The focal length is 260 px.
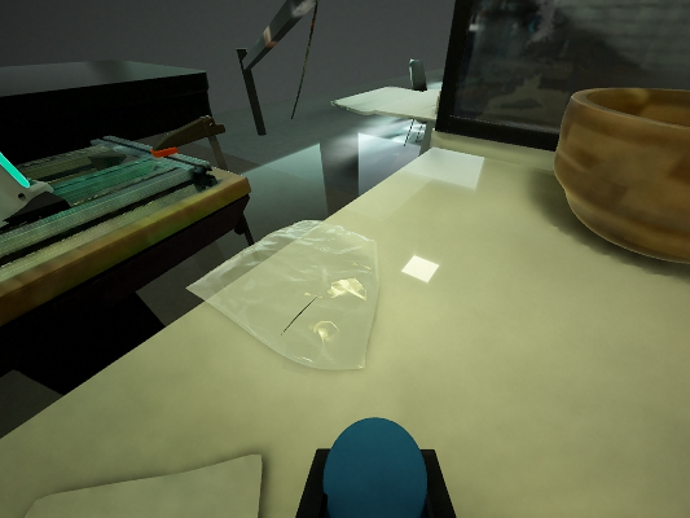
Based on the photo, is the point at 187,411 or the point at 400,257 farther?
the point at 400,257

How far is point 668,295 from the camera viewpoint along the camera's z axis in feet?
0.76

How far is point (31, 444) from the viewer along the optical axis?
0.637 feet

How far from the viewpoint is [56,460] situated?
186 millimetres

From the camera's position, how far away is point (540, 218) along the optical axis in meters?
0.35

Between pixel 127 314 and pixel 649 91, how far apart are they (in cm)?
81.7

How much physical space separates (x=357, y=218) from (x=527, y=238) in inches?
9.14

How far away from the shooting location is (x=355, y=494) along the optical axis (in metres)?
0.07

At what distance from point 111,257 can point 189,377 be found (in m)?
0.24

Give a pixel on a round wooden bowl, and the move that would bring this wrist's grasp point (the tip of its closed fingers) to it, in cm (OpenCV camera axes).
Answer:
(629, 163), offset (26.6, -16.5, 13.2)

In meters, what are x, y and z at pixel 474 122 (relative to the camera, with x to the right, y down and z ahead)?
(0.302, -0.310, 0.558)

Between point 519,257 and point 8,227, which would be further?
point 8,227

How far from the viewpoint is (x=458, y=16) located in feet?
1.58

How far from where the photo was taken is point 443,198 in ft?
1.35

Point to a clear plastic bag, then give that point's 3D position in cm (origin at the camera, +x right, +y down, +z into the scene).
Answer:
(328, 289), at (-1.0, 2.7, 23.4)

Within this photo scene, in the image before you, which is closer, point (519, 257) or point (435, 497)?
point (435, 497)

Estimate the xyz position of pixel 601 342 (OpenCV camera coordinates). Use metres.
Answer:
(0.229, 0.074, 0.203)

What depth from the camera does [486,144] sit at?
0.57 m

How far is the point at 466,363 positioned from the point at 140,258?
42.7 cm
